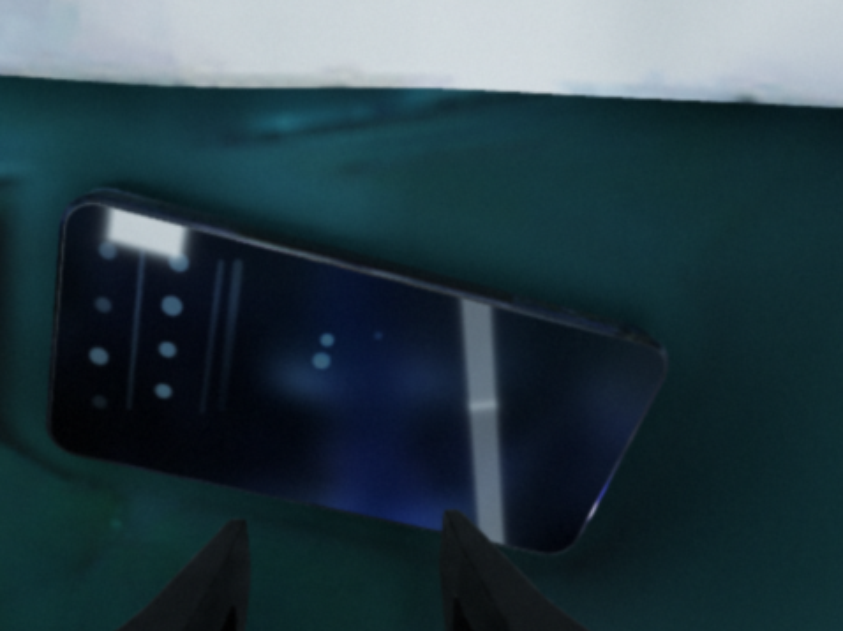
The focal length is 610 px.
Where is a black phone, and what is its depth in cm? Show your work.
Location: (335, 360)
Opposite edges: (53, 311), (622, 459)
Apparent size = sqrt((622 - 53)^2 + (459 - 311)^2) = 588 px
Physical size: about 16.2 cm
Depth = focal length * physical size / apparent size = 610 * 16.2 / 588 = 16.8 cm
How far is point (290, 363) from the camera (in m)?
0.164
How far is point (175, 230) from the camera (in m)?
0.149
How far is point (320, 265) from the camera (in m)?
0.153
